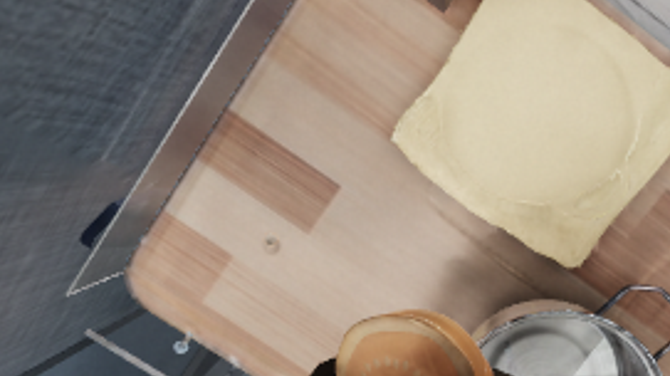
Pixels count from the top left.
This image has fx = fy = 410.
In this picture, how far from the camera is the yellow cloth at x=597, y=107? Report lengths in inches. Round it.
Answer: Looks like 6 inches.
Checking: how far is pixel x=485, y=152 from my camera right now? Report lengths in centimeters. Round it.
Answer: The camera is 18 centimeters from pixel x=485, y=152.
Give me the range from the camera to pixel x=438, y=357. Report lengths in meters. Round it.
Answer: It's about 0.11 meters away.
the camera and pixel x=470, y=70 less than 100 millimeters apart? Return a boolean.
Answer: False
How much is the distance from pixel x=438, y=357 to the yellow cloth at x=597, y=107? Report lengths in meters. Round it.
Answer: Estimated: 0.13 meters.
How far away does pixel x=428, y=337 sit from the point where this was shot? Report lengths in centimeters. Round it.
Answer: Depth: 11 centimeters.
